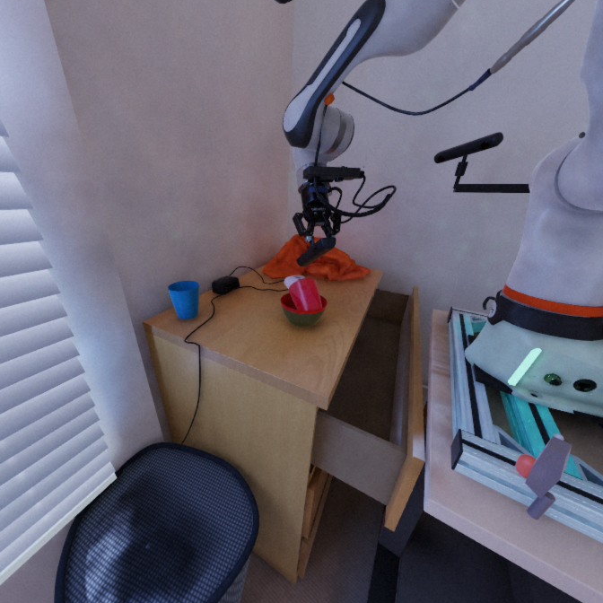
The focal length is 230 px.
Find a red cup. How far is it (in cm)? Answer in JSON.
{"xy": [303, 301], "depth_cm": 56.0}
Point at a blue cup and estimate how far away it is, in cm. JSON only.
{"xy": [181, 293], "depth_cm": 56.4}
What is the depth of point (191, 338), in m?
0.53
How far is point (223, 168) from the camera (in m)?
0.78
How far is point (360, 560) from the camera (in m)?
0.75
